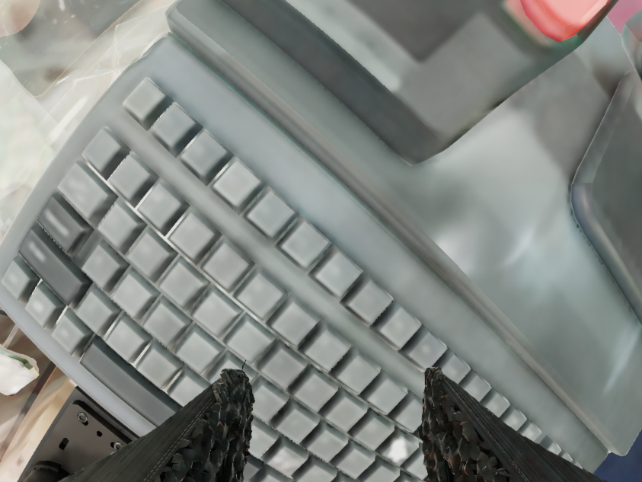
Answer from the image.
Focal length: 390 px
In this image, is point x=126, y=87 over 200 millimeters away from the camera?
no
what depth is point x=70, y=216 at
The depth of point x=70, y=216 is 149 millimeters.
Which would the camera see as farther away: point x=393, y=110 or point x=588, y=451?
When point x=393, y=110 and point x=588, y=451 are compared by camera distance, the farther is point x=588, y=451.
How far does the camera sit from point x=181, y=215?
The camera depth at point x=181, y=215 is 162 millimeters.
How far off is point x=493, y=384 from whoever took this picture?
Point x=493, y=384 has a depth from the camera of 186 millimeters.
